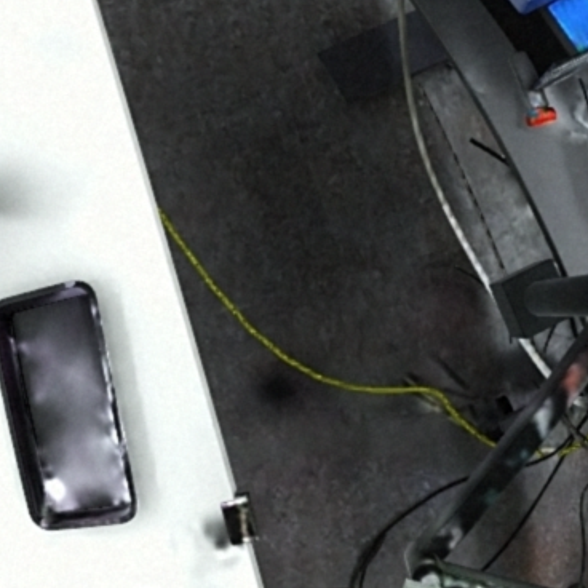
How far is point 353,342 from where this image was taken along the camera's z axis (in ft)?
4.390

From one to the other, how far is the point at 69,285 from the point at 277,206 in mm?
843

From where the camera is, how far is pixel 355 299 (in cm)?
134.0

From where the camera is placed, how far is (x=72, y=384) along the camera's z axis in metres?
0.574

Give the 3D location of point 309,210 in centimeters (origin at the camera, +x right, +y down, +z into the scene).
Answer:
(3.5, -18.2, 135.2)

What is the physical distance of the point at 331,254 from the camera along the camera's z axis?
1346 mm

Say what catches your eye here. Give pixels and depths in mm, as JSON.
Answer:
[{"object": "black tray", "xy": [67, 468], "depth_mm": 572}]

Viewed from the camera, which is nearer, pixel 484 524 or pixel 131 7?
pixel 484 524

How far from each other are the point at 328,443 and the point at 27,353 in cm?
87.3

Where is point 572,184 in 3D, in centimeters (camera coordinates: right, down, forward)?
(28.4, -11.7, 59.0)

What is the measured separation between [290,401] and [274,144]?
1.857 feet

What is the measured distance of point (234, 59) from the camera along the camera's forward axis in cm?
137.2

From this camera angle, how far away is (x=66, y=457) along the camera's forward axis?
22.53 inches

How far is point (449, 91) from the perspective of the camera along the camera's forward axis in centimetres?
134.0

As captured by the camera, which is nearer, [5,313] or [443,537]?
[443,537]

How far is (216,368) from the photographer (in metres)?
1.355

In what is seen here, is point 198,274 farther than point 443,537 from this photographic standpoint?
Yes

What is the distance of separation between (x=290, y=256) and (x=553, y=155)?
810 mm
